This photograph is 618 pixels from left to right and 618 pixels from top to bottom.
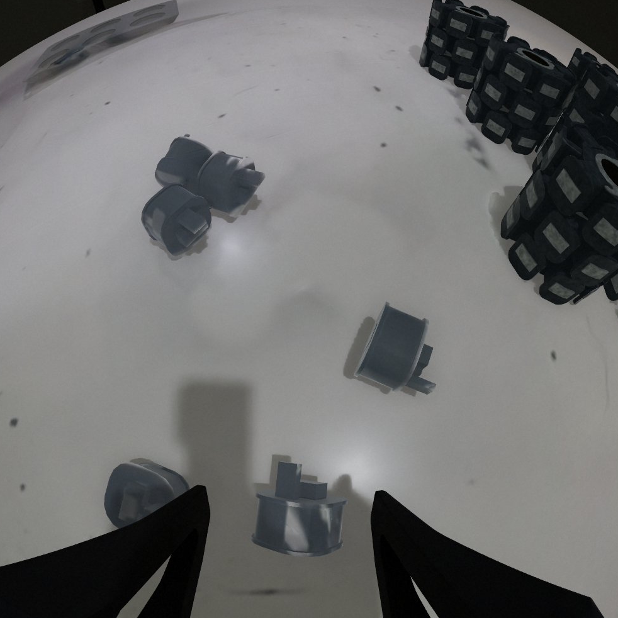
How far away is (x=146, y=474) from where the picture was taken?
0.361 ft

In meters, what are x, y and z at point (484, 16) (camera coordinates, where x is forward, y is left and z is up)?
(0.204, -0.172, 0.281)

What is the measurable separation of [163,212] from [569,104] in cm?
27.3

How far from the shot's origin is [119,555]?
44 millimetres

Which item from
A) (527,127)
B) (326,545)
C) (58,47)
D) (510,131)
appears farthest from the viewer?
(58,47)

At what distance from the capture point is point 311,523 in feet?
0.310

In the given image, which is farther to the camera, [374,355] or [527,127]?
[527,127]

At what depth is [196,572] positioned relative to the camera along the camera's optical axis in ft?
0.244

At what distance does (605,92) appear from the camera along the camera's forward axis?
4.57 inches

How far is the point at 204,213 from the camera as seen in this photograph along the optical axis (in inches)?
6.50

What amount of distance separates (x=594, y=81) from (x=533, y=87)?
0.184ft

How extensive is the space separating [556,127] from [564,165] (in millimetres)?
114

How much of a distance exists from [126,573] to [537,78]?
318 millimetres

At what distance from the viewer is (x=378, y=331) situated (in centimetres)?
12.3

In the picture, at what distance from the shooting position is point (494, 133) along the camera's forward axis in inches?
8.52

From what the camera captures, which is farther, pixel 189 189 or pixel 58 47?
pixel 58 47

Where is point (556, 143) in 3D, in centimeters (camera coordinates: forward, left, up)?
(12.3, -12.7, 8.4)
